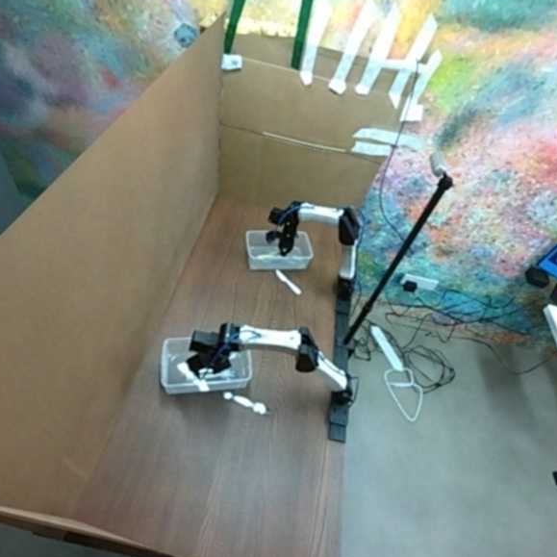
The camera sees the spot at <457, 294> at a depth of 2.39 m.
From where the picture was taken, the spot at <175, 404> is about 1.28 m away.
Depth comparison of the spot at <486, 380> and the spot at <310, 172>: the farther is the spot at <486, 380>.
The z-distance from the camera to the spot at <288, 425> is 1.30 m.
